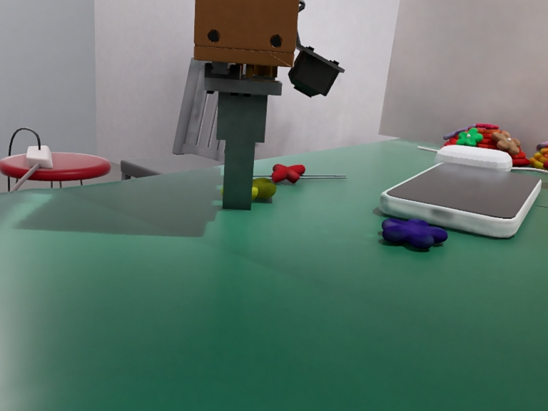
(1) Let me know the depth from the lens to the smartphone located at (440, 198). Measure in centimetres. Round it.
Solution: Close to 31 centimeters.
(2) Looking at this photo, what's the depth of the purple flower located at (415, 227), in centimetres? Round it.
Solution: Somewhere near 26 centimeters.
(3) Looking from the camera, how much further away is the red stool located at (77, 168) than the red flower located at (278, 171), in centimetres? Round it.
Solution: Around 127 centimeters deeper.
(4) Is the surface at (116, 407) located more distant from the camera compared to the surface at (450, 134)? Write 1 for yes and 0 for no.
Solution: 0
